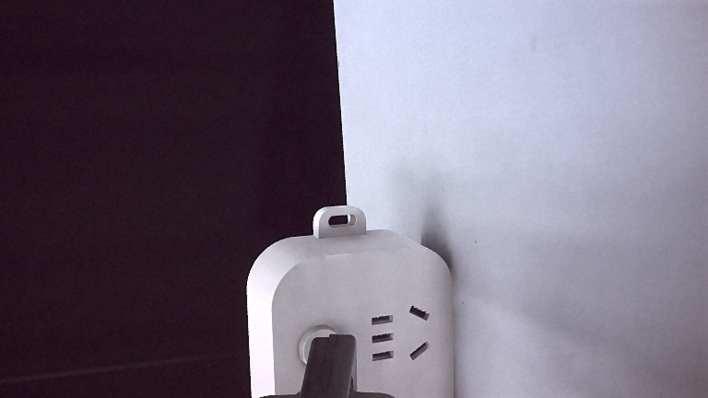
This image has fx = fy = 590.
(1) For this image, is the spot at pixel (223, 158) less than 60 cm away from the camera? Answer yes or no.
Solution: No.
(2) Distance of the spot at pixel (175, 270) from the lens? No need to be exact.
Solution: 121 cm.
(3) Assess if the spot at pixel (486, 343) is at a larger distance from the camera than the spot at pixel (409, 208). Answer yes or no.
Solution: No.
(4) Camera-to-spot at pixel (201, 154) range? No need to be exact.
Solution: 125 cm from the camera.
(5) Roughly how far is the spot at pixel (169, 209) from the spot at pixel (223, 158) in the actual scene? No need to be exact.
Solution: 15 cm or so.
